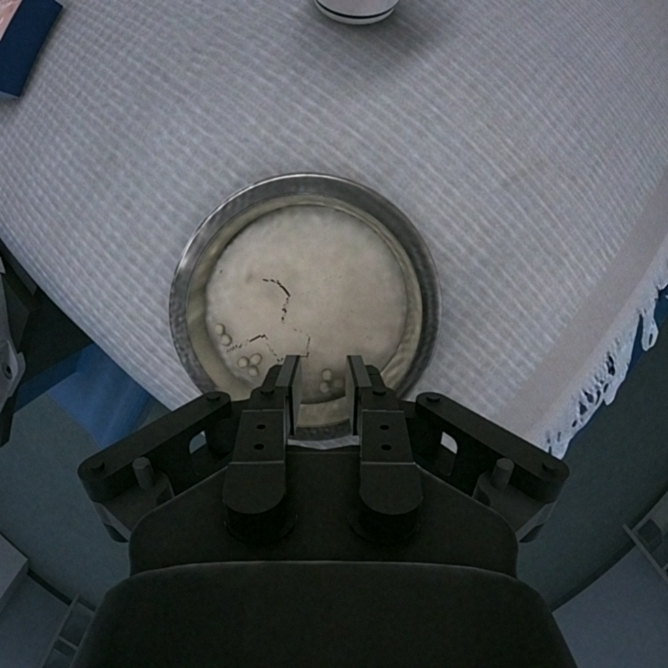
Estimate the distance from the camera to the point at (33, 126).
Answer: approximately 0.144 m
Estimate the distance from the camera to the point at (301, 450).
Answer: approximately 0.085 m
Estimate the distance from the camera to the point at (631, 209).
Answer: approximately 0.172 m
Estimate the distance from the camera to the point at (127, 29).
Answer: approximately 0.129 m
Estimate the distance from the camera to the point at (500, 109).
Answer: approximately 0.157 m
